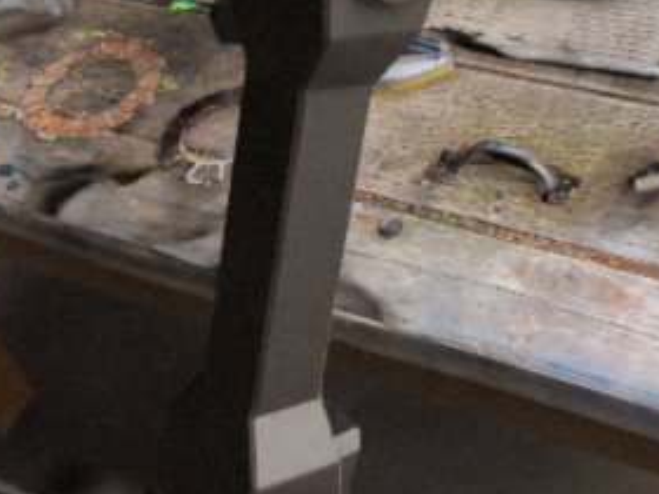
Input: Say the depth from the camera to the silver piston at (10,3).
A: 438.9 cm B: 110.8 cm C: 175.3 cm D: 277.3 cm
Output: B
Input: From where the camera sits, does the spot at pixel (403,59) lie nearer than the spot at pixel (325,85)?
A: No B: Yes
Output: A
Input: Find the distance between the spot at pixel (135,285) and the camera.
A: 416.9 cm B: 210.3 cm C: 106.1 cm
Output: C
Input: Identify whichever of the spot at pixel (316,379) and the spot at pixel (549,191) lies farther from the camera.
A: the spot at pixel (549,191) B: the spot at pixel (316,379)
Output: A
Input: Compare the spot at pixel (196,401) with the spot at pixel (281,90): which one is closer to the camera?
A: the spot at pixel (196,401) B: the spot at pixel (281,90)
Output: B
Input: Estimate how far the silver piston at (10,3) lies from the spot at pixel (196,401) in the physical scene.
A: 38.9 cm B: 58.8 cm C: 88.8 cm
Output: B
